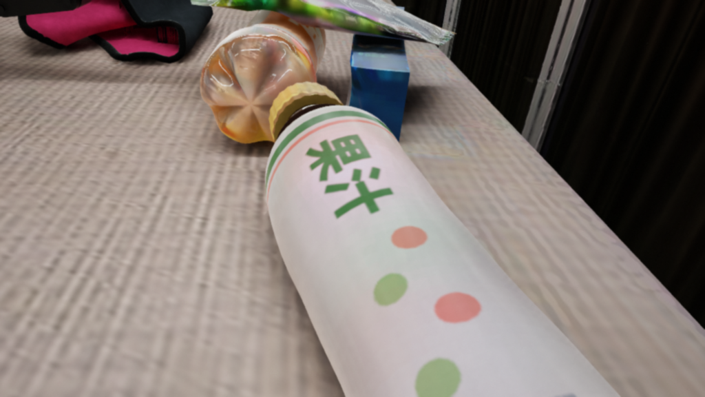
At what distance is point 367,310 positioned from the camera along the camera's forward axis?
0.11 meters

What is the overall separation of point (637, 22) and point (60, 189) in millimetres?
623

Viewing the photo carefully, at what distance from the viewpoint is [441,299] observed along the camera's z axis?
0.10m

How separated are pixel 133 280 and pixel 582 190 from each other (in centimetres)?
63.9

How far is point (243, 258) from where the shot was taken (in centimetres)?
19.0

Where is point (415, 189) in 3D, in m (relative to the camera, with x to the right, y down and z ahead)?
(0.020, -0.003, 0.142)

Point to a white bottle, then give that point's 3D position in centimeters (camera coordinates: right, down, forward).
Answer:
(341,233), at (-0.3, 1.0, 13.2)

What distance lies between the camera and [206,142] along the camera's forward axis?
0.28 m

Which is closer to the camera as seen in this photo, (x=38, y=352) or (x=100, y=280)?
(x=38, y=352)

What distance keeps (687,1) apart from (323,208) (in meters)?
0.56

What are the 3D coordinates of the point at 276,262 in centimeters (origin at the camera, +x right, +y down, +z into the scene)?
(-3.2, 2.7, 18.9)

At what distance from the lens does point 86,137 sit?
0.889 ft

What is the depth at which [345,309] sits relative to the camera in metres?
0.12

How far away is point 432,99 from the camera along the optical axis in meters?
0.37

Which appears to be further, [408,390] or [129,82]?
[129,82]

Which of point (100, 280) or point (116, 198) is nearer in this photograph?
point (100, 280)

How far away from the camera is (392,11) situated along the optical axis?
0.32 m
